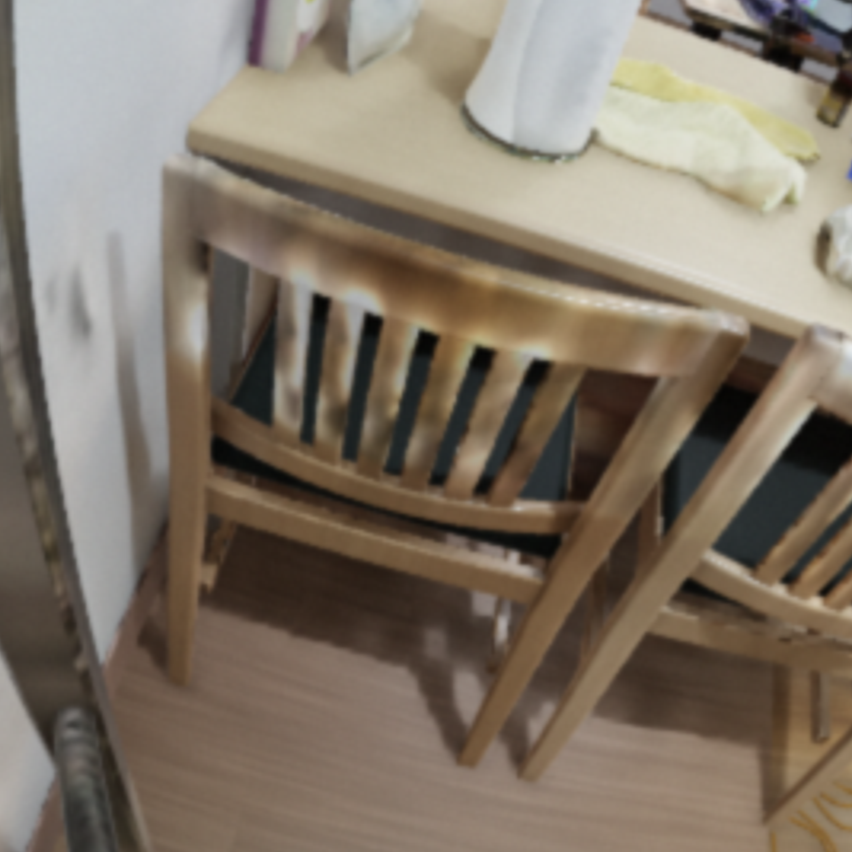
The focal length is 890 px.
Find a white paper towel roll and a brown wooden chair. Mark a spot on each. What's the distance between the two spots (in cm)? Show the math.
White paper towel roll: at (544, 81), depth ≈ 93.4 cm
Brown wooden chair: at (445, 394), depth ≈ 75.9 cm
Offset in the image plane ≈ 34.1 cm
Depth offset = 93.4 − 75.9 = 17.5 cm
Straight-line distance = √(offset in the image plane² + depth offset²) = √(34.1² + 17.5²) = 38.3 cm
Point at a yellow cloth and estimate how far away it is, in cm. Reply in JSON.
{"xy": [738, 145], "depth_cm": 107.2}
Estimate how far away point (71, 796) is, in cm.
28.1
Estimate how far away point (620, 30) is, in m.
0.911
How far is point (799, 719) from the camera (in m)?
1.410
